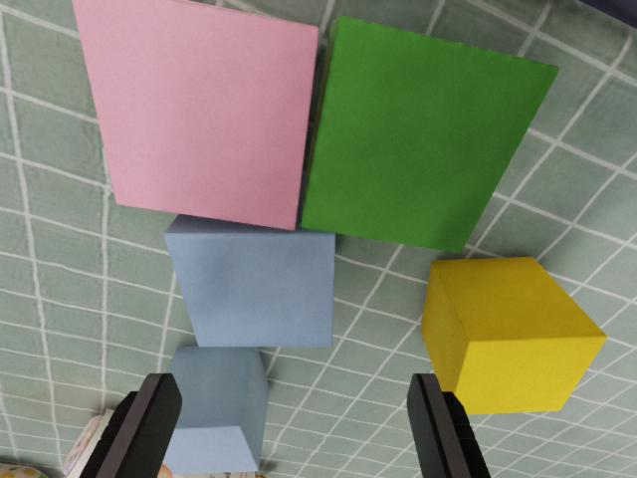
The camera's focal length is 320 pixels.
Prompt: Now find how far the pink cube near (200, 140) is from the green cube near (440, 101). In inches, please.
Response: 3.2

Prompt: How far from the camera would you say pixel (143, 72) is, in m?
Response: 0.098

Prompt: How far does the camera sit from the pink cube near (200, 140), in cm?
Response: 10.9

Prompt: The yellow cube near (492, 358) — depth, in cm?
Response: 17.3

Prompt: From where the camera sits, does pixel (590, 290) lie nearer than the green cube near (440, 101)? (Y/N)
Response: N.

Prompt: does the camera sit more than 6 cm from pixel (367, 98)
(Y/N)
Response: Y.

